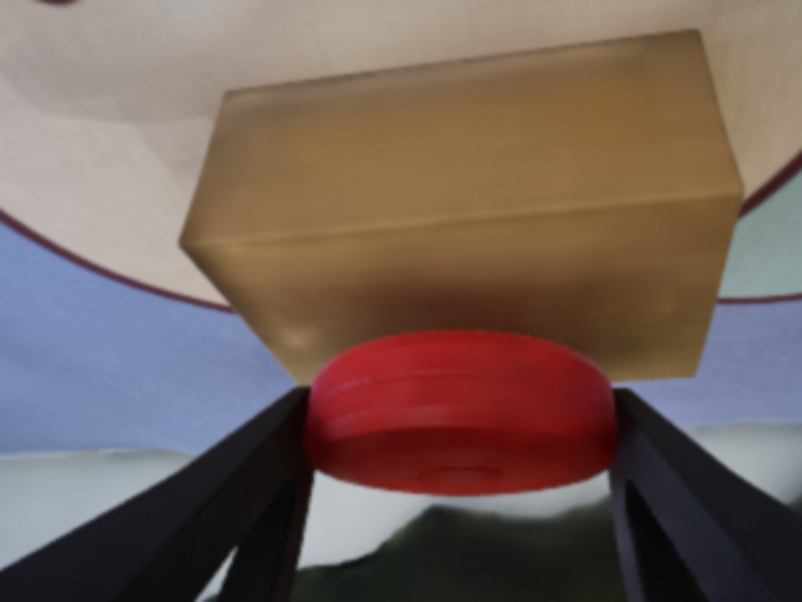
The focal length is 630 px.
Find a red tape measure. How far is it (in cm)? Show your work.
Position in the image: (531, 394)
Endpoints: (308, 413), (614, 413)
Apparent size = 614 - 308 = 306 px
Actual size: about 4.6 cm
Distance = focal length * actual size / apparent size = 630 * 4.6 / 306 = 9.5 cm
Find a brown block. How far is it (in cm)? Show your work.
Position in the image: (339, 170)
Endpoints: (195, 265), (743, 196)
Apparent size = sqrt((743 - 195)^2 + (265 - 196)^2) = 552 px
Actual size: about 8.5 cm
Distance = focal length * actual size / apparent size = 630 * 8.5 / 552 = 9.7 cm
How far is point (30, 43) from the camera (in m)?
0.11
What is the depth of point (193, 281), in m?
0.17
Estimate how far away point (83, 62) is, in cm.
11.3
